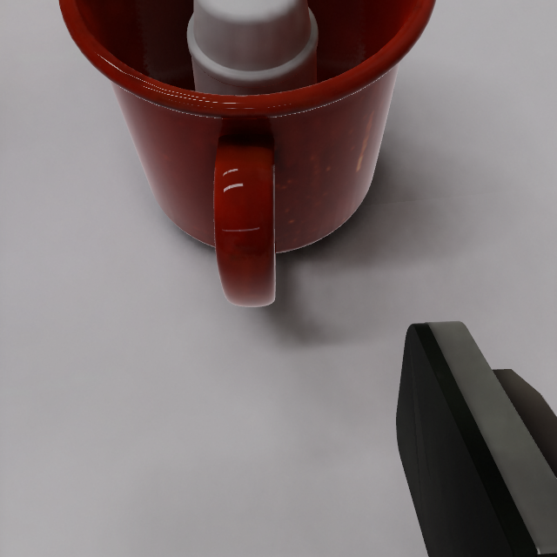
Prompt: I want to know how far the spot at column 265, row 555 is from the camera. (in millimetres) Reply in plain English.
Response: The distance between the lens and the spot at column 265, row 555 is 157 mm.

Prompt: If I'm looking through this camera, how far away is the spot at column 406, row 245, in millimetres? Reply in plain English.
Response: The camera is separated from the spot at column 406, row 245 by 197 mm.

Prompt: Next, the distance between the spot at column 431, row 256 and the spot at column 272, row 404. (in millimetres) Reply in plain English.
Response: The distance from the spot at column 431, row 256 to the spot at column 272, row 404 is 73 mm.

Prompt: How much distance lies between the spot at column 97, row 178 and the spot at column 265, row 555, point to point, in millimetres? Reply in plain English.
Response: The straight-line distance between the spot at column 97, row 178 and the spot at column 265, row 555 is 138 mm.

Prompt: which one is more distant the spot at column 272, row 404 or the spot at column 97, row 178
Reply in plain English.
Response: Between the spot at column 272, row 404 and the spot at column 97, row 178, the object deeper in the scene is the spot at column 97, row 178.

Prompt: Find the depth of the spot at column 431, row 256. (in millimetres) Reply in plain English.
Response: The camera depth at the spot at column 431, row 256 is 195 mm.

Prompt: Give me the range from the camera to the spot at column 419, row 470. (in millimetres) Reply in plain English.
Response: The distance from the camera to the spot at column 419, row 470 is 71 mm.

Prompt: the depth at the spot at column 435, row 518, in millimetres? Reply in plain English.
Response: The spot at column 435, row 518 is at a depth of 64 mm.

